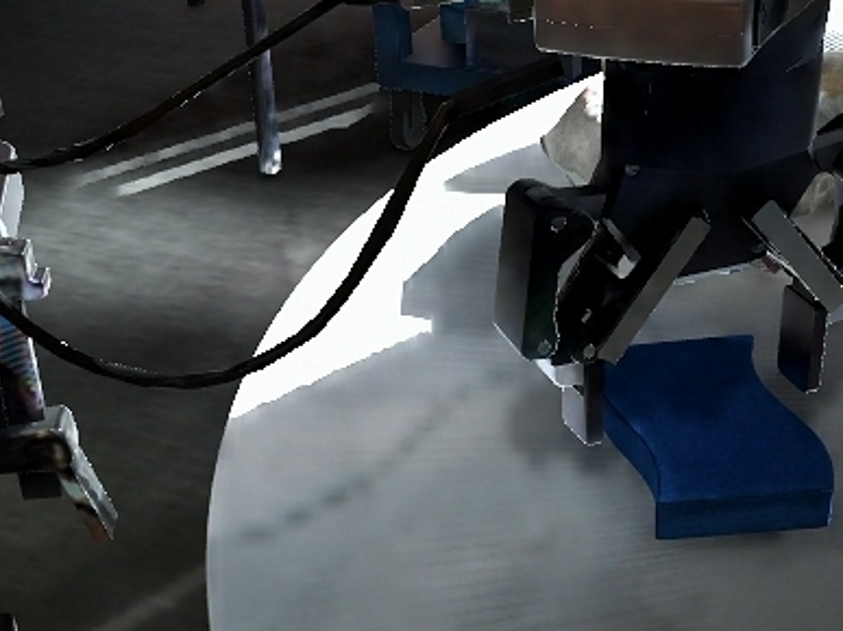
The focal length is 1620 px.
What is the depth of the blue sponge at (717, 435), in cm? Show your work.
Real span ~ 7.4 cm
Edge pixels: (614, 444), (812, 428)
Span in pixels = sqrt((812 - 614)**2 + (444 - 428)**2) = 199 px
Depth = focal length * real span / span in pixels = 1620 * 7.4 / 199 = 60.2 cm
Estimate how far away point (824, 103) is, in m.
0.774
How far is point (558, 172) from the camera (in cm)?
85.0
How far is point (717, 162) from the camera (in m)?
0.531
